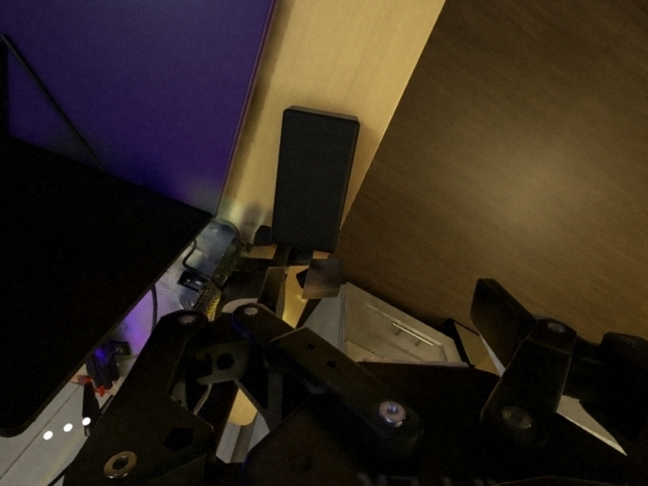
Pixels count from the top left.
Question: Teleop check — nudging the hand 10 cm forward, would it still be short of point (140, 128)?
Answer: yes

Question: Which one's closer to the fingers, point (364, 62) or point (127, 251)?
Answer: point (127, 251)

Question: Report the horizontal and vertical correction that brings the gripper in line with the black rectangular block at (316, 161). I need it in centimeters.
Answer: left: 3.2, up: 3.4

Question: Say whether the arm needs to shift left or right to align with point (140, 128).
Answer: left

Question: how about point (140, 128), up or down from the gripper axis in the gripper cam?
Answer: up

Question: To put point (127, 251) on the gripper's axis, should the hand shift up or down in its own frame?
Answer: down

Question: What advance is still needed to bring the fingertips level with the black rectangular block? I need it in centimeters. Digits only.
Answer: 19.9

